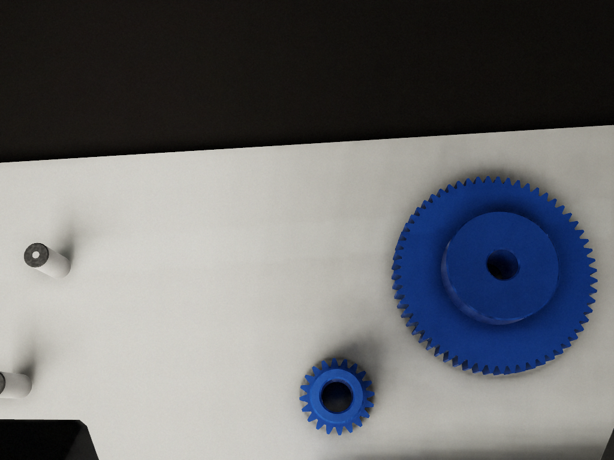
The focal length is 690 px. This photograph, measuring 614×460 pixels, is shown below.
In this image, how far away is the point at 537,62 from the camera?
0.25 meters

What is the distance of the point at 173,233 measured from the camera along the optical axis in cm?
23.0

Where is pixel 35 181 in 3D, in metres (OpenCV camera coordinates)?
(-0.093, -0.017, 0.237)

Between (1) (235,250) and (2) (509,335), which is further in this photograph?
(1) (235,250)

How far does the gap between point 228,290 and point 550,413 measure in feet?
0.35

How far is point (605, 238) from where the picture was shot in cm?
22.4

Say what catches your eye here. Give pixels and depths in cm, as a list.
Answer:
- small blue gear (337, 372): 19.6 cm
- large blue disc gear (530, 297): 20.0 cm

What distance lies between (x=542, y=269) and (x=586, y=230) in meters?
0.03

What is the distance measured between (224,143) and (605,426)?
15.5 centimetres

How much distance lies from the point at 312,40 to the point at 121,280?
0.363 feet

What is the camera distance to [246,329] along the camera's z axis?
0.22 meters

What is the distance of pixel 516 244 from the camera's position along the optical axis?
204 millimetres

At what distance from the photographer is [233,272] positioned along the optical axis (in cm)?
22.6

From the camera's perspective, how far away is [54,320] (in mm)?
224

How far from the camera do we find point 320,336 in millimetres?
220

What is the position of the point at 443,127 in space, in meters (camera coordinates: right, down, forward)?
(0.048, -0.036, 0.244)

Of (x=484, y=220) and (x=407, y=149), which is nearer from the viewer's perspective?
(x=484, y=220)

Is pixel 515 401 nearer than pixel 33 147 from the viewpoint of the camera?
Yes
